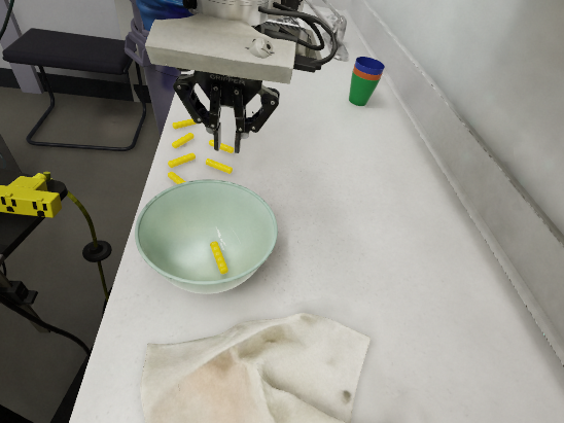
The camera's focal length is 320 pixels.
Operator: At what distance from the camera does the black chair at pixel (x=62, y=48) appear?
[A] 45.4 centimeters [B] 340.2 centimeters [C] 173.9 centimeters [D] 88.9 centimeters
Robot: [C] 173.9 centimeters
Operator: closer to camera: pixel (x=380, y=216) or pixel (x=174, y=420)?
[A] pixel (x=380, y=216) [B] pixel (x=174, y=420)
Robot: [B] pixel (x=174, y=420)
Operator: How far is the green bowl at pixel (x=182, y=209) from where the picture was taken?
[A] 10.1 centimeters [B] 4.7 centimeters [C] 45.8 centimeters [D] 21.5 centimeters
Robot: [C] 45.8 centimeters
